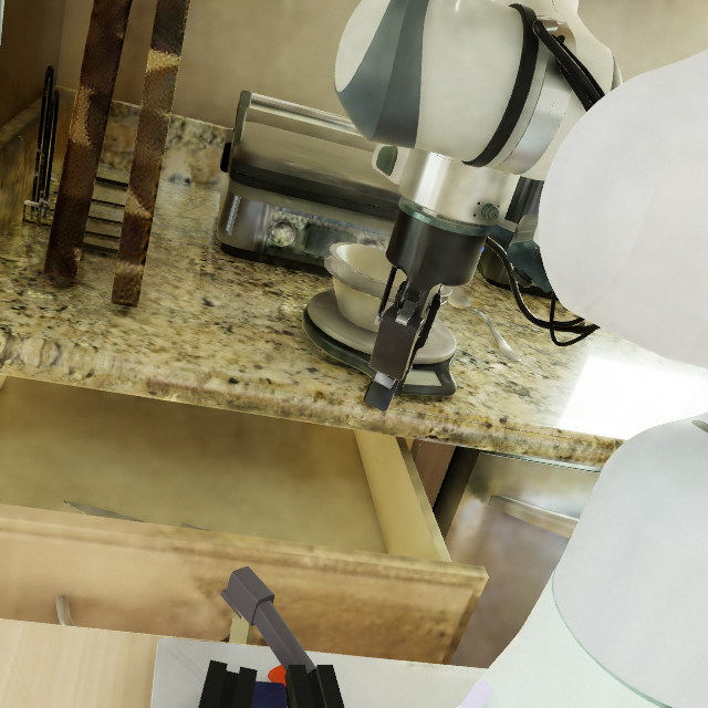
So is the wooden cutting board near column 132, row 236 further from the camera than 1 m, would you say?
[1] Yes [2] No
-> [2] No
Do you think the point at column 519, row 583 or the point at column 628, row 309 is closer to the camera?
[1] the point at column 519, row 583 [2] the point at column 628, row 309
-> [2] the point at column 628, row 309
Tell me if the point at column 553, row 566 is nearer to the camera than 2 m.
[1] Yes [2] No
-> [1] Yes
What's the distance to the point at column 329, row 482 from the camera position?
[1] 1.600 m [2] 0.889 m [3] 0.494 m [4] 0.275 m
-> [2] 0.889 m
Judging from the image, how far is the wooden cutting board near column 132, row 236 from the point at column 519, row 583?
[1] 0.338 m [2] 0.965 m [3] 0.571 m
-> [3] 0.571 m
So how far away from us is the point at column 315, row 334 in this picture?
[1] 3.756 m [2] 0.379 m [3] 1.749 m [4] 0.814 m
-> [4] 0.814 m
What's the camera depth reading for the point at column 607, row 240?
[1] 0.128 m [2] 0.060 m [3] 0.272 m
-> [3] 0.272 m
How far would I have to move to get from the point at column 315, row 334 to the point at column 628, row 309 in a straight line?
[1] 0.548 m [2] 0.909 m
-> [1] 0.548 m
